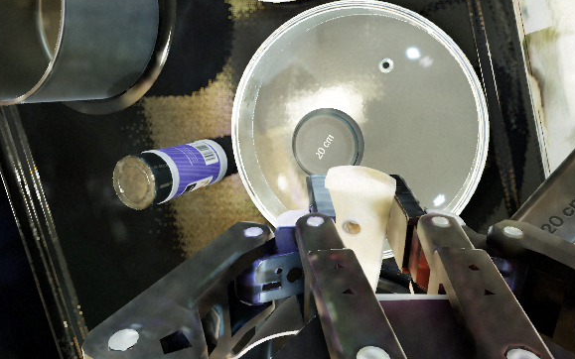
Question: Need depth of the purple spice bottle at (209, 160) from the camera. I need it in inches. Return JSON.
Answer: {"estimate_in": 15.3}

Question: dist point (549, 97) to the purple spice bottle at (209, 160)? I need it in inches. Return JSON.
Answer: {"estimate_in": 12.3}

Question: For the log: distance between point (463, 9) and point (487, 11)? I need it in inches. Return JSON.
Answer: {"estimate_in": 0.7}

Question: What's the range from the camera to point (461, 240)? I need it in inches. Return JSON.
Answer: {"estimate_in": 4.5}

